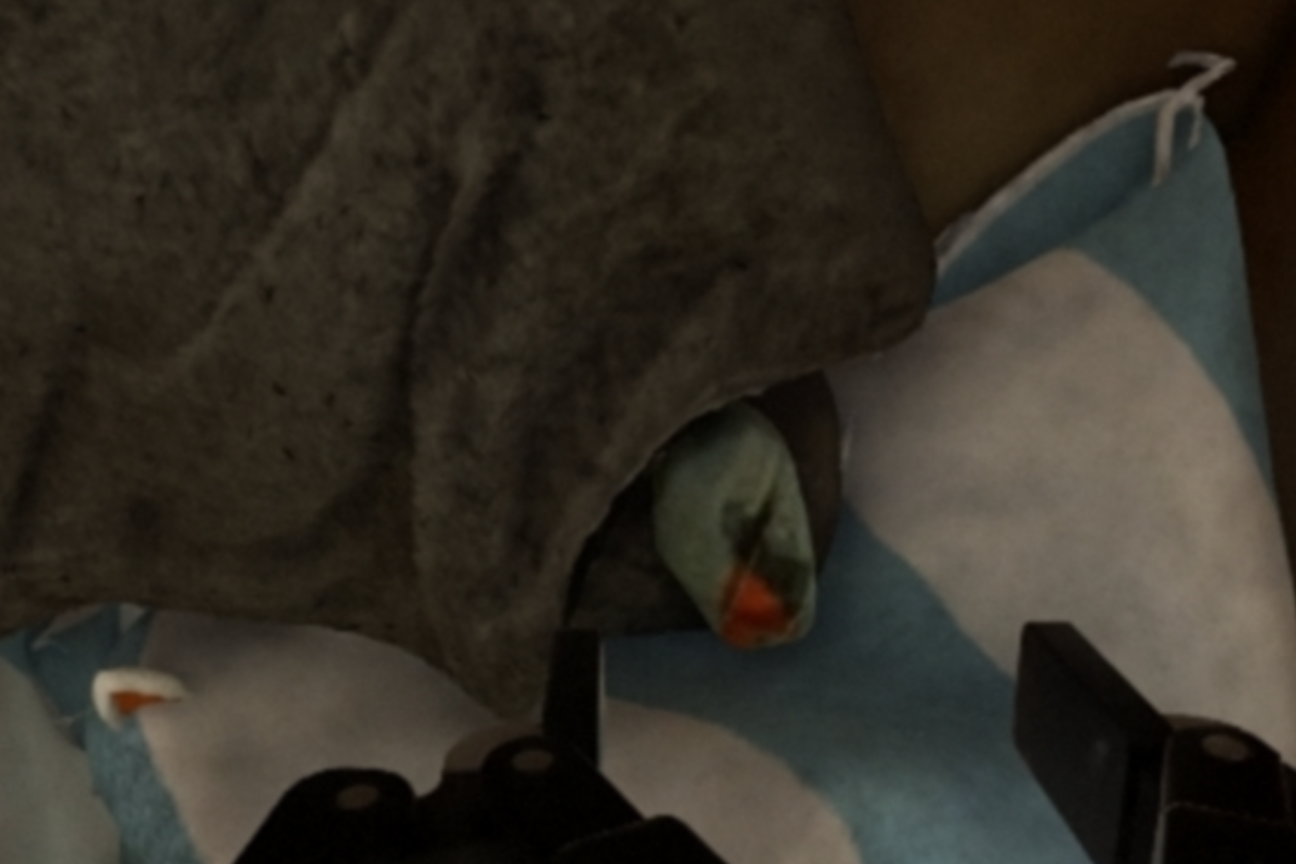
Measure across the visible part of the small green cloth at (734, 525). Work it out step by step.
Real span ≈ 3.8 cm
Edges: (656, 540), (805, 513)
Span in the image = sqrt((805 - 656)^2 + (540 - 513)^2) = 151 px
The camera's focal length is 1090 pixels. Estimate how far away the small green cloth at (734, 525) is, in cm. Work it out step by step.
Depth = focal length * real span / span in the image = 1090 * 3.8 / 151 = 27.4 cm
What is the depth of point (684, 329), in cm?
23.9
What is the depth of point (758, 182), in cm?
24.3
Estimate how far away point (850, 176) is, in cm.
25.3
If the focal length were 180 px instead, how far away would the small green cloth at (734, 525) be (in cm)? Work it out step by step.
Depth = focal length * real span / span in the image = 180 * 3.8 / 151 = 4.5 cm
